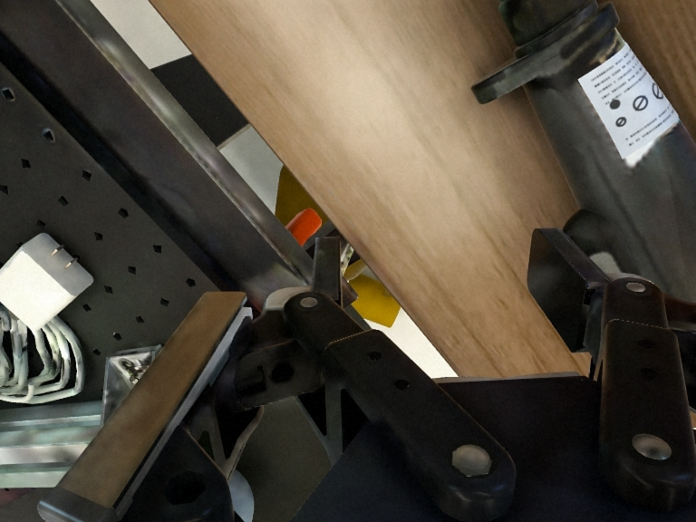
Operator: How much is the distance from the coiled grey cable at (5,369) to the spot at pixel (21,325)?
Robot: 48mm
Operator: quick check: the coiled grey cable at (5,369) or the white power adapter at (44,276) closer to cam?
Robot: The white power adapter
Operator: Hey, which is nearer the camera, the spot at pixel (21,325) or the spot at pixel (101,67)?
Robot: The spot at pixel (101,67)
